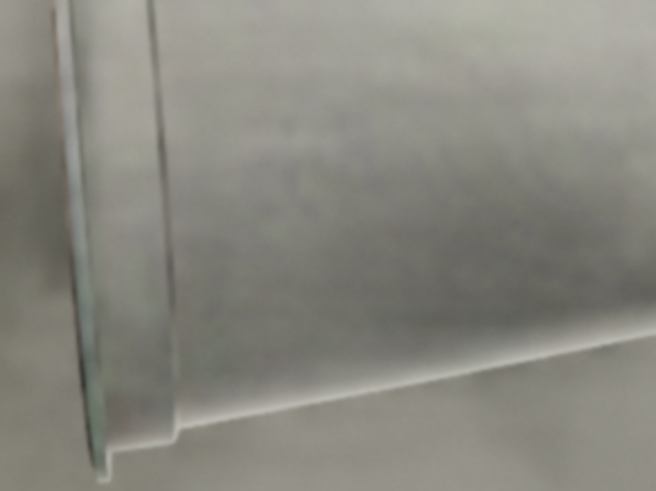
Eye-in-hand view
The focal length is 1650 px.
1. Report the point-to-point distance between the spot at [598, 224] and the white tapered cylinder at pixel [488, 136]. Round it. Spell it out.
one centimetre
2. If you measured straight from the spot at [375, 449] to the spot at [102, 309] with a ruler, what would you get? Round it. Spell it out.
seven centimetres
3. What distance separates the white tapered cylinder at pixel [488, 136] from the camera? Round it. Spell it out.
eleven centimetres
4. what is distance of the spot at [598, 224] to the camera
Round it. Spell it out.
eleven centimetres
